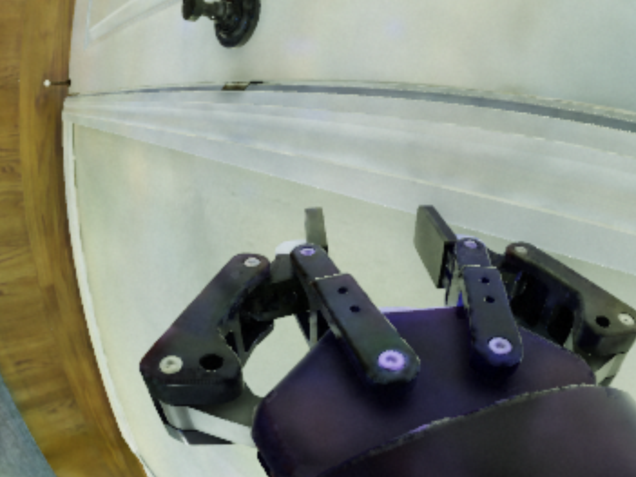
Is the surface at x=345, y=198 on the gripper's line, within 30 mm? Yes.
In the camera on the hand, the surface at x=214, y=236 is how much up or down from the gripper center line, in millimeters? You need 100 mm down.
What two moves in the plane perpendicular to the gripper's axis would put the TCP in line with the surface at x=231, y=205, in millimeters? It's 101 mm left and 59 mm down.
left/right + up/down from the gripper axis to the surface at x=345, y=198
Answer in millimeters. The gripper should go 1 mm left and 19 mm down.
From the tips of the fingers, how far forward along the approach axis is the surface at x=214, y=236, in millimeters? Looks like 193 mm.
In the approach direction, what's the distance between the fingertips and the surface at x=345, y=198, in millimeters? Approx. 85 mm.
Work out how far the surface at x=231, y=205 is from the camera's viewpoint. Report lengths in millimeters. 351 mm.
